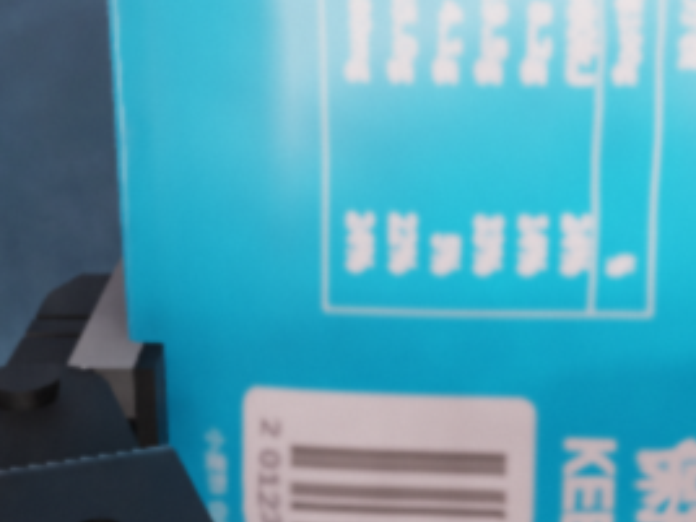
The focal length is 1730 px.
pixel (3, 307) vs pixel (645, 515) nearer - pixel (645, 515)
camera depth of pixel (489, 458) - 13.3 cm
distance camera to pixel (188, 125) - 12.7 cm
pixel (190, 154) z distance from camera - 12.7 cm
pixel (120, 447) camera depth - 11.3 cm
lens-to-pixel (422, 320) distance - 12.9 cm
